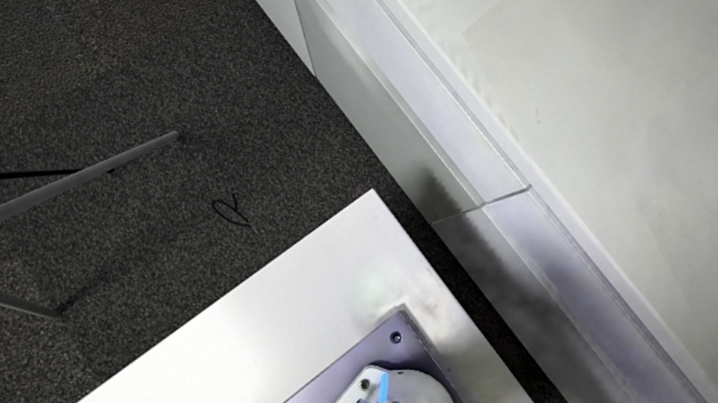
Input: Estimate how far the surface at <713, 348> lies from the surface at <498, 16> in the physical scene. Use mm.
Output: Roughly 438 mm
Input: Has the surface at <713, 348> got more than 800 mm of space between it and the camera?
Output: No
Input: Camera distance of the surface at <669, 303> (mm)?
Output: Roughly 380 mm
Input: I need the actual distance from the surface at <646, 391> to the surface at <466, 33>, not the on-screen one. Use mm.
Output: Roughly 579 mm
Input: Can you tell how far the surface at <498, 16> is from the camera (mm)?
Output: Roughly 421 mm
